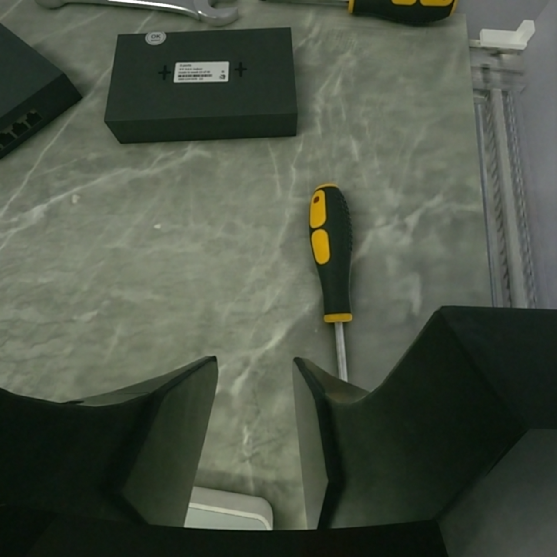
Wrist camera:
* **distance between the black flat box at (244, 62) and point (409, 1):** 17.5 cm
* **true distance point (108, 33) to point (34, 314):** 29.4 cm
* **point (314, 300) vs the black flat box at (244, 62) nearer camera:** point (314, 300)
